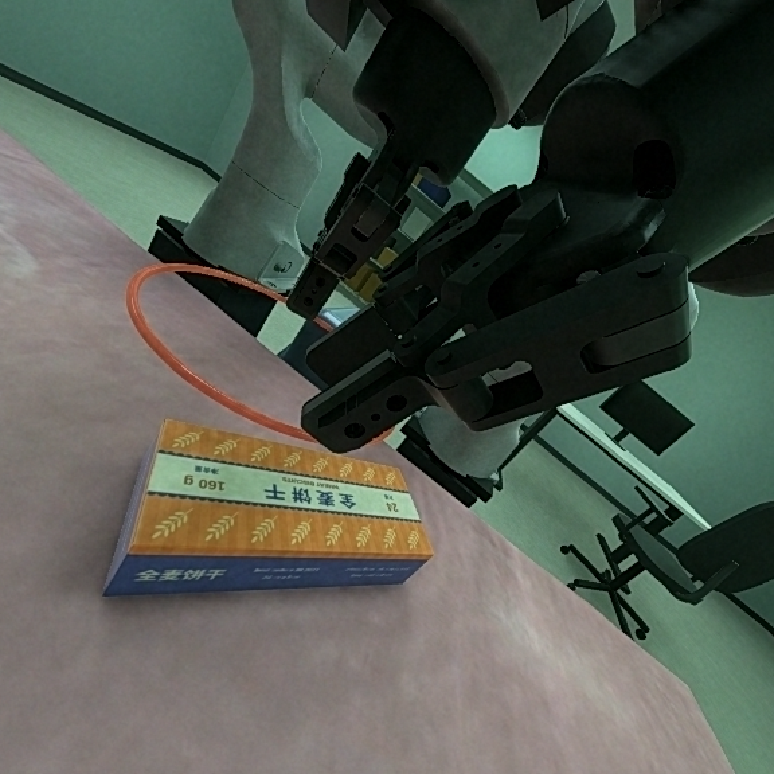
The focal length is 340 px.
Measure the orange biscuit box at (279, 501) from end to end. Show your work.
Actual span ≈ 19.7 cm
Opposite edges: (127, 508), (410, 496)
Span in the image = √((410 − 127)² + (508 − 496)²) = 283 px
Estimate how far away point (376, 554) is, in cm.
24.3
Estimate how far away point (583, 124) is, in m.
0.10
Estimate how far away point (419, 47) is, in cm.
16.6
